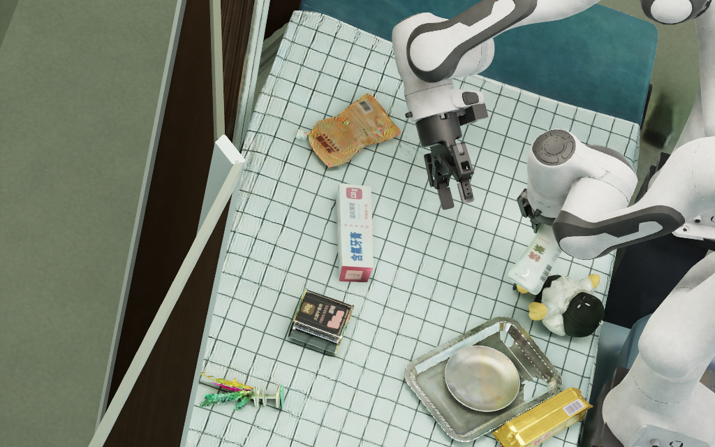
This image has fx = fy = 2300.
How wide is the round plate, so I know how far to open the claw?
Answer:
About 0.13 m.
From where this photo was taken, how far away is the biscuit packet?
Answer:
About 3.94 m.
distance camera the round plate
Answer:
About 4.00 m.
